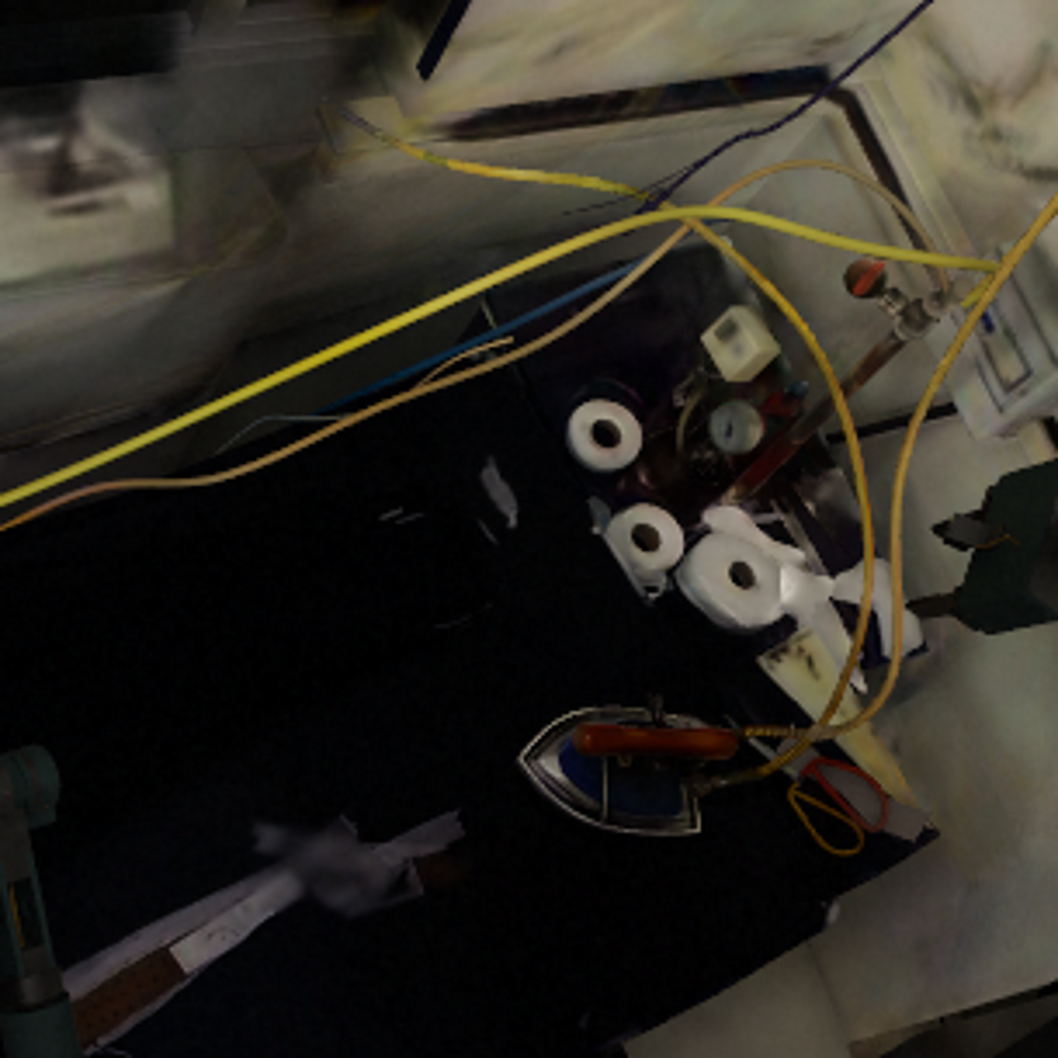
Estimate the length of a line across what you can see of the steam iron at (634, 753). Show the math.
Real span ≈ 17.5 cm
Opposite edges: (594, 708), (700, 828)
Span in the image = sqrt((700 - 594)^2 + (828 - 708)^2) = 160 px
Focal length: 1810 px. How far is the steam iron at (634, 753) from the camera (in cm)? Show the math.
Depth = focal length * real span / span in the image = 1810 * 17.5 / 160 = 198.0 cm
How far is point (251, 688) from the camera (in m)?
1.851
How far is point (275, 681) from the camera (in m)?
1.861
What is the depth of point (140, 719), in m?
1.804
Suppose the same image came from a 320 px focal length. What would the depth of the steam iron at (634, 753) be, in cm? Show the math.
Depth = focal length * real span / span in the image = 320 * 17.5 / 160 = 35.0 cm
